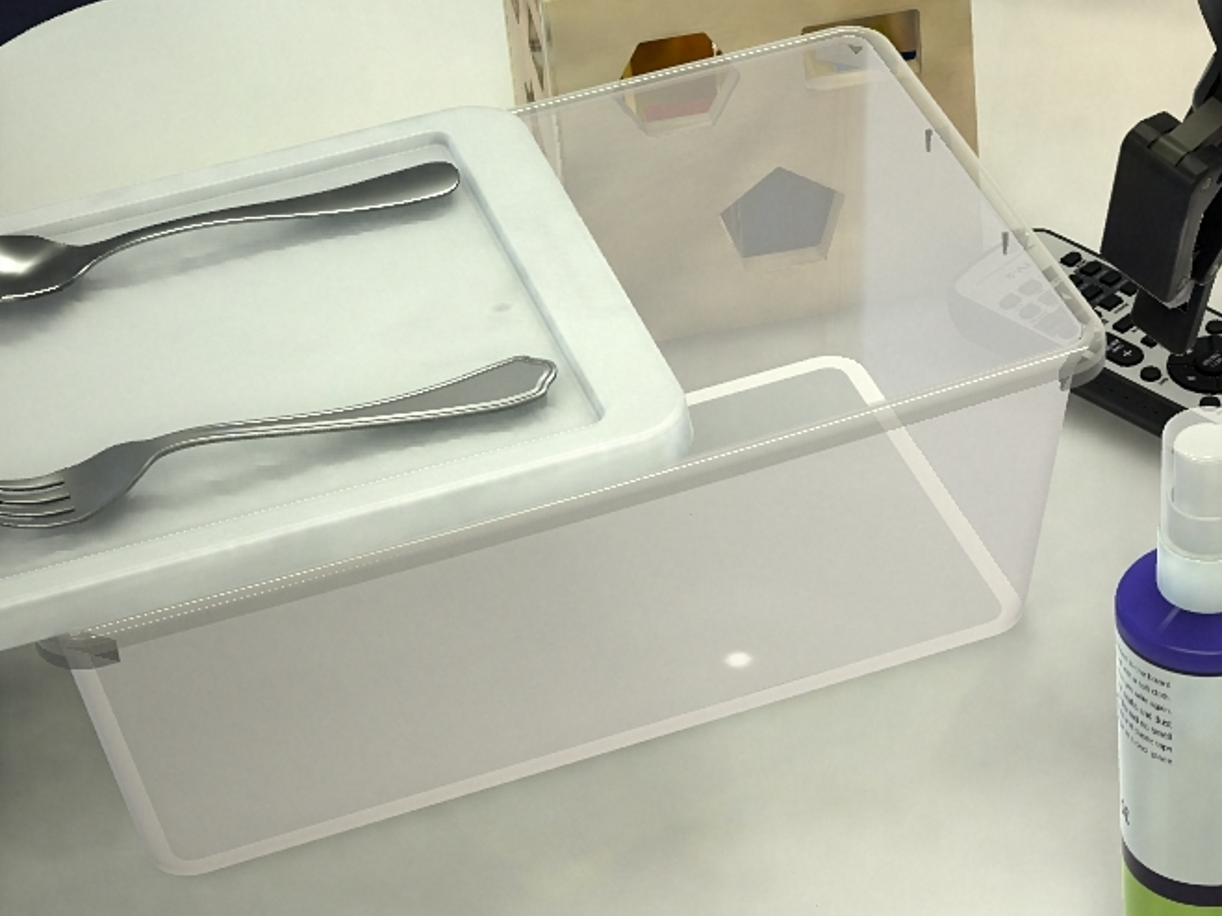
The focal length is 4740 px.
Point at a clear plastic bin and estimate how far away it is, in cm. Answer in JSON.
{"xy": [499, 651], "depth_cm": 138.0}
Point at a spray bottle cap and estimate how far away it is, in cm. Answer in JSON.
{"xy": [1215, 496], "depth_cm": 122.9}
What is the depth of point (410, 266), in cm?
143.0
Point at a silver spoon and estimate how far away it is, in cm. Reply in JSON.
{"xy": [39, 258], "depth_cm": 143.0}
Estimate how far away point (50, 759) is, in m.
1.44
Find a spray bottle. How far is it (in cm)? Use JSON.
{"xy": [1208, 668], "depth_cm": 124.7}
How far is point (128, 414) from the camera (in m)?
1.37
